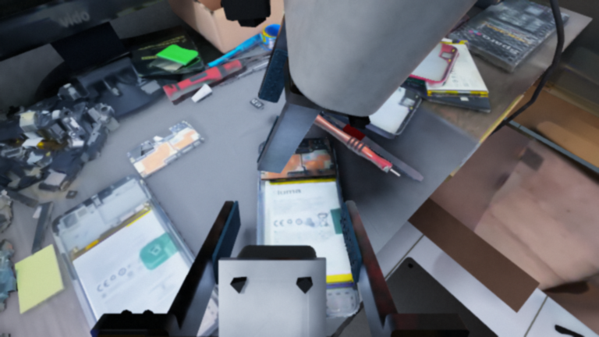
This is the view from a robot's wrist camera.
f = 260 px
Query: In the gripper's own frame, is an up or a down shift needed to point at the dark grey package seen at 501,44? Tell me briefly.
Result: It's up.
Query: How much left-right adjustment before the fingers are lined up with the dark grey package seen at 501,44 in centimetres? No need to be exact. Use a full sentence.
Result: The arm's lateral step to align the jaws with the dark grey package is 26 cm to the right.
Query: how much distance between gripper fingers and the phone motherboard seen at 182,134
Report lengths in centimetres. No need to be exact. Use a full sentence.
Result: The phone motherboard seen at 182,134 is located 16 cm from the end effector's fingertips.
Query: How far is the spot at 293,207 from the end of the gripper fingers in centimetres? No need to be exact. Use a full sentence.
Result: Right now, the spot at 293,207 is 3 cm from the gripper tips.
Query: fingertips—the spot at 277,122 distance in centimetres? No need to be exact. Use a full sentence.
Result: Distance from the claw tips to the spot at 277,122 is estimated at 6 cm.
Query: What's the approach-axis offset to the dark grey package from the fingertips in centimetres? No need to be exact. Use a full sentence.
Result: The gripper's remaining advance to be level with the dark grey package is 22 cm.
